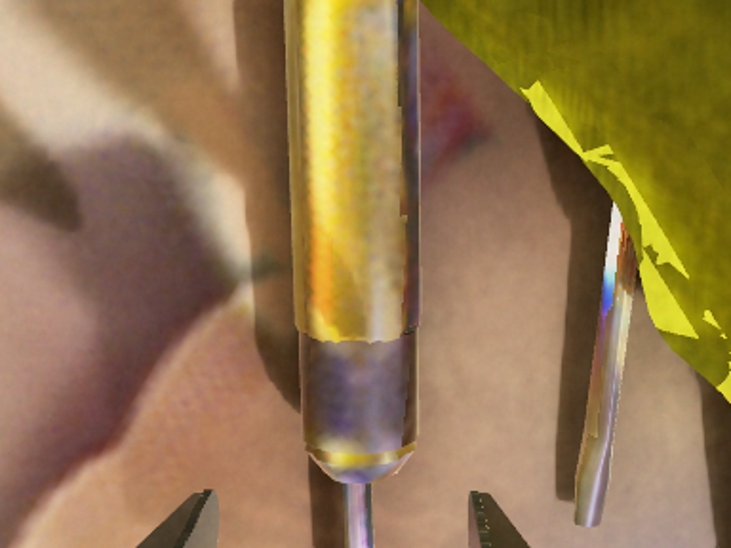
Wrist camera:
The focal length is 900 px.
The thin rod located at (619, 309) and the point at (200, 526): which is further from the camera? Reply in plain English.
=> The farther one is the thin rod located at (619, 309).
Next, the distance between the yellow screwdriver located at (362, 101) and the point at (328, 313). Reply in plain English.
=> Estimated: 1.2 inches.
Quick one: depth of the yellow screwdriver located at (362, 101)? Reply in plain English.
=> I'd estimate 4.8 inches.
Tell me how far it is between the point at (617, 259) and the thin rod located at (619, 309). Reply in plain English.
=> Close to 0.3 inches.
Find the distance between the point at (393, 375) and the camera. Reply in plain English.
=> 5.1 inches from the camera.
What's the spatial distance between the point at (200, 526) and the point at (621, 170)? Reply in plain English.
=> Roughly 2.9 inches.
What's the range from the camera to the point at (415, 427)? Reply in plain English.
=> Close to 5.3 inches.
